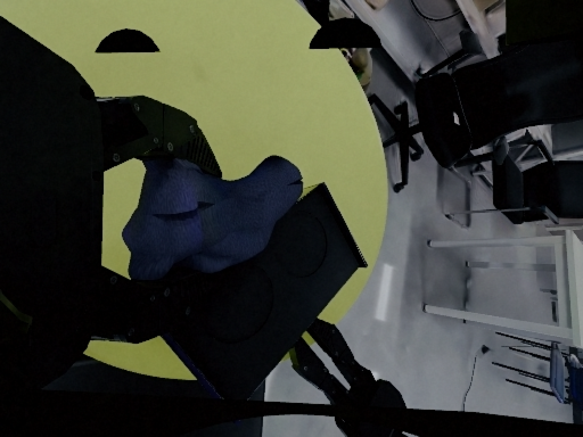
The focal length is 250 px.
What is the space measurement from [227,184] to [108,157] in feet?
0.329

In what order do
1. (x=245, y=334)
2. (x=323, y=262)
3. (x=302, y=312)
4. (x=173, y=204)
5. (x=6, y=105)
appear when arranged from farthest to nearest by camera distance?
(x=323, y=262) > (x=302, y=312) > (x=245, y=334) > (x=173, y=204) > (x=6, y=105)

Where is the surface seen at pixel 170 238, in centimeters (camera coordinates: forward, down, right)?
(14.4, 1.1, -6.9)

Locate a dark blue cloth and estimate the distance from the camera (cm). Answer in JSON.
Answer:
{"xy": [221, 220], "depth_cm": 17.3}

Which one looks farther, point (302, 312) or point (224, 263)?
point (302, 312)

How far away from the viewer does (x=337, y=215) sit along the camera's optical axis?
34.4 cm

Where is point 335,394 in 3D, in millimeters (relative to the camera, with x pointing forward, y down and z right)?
(325, 227, 57)

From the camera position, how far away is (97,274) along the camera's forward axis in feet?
0.239

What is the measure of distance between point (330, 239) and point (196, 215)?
227 mm

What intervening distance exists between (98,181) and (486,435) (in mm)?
91

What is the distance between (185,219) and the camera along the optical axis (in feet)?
0.477

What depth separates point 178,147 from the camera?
5.49 inches

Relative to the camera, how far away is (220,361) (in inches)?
9.80

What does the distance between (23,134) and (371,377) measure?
1.369 feet

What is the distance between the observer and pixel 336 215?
0.346 m

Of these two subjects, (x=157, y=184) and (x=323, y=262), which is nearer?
(x=157, y=184)

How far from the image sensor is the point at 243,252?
0.629 feet

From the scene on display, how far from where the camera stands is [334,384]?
33.1 centimetres
